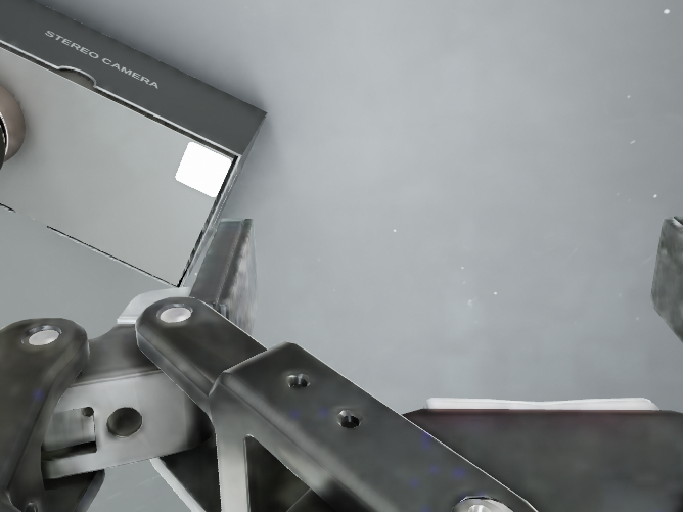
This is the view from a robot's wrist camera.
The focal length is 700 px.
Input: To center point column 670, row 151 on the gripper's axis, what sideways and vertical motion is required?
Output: 182 mm to the right, 64 mm down
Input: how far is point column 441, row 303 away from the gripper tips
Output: roughly 342 mm
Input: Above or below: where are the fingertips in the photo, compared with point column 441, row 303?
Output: above
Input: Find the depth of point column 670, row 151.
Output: roughly 424 mm
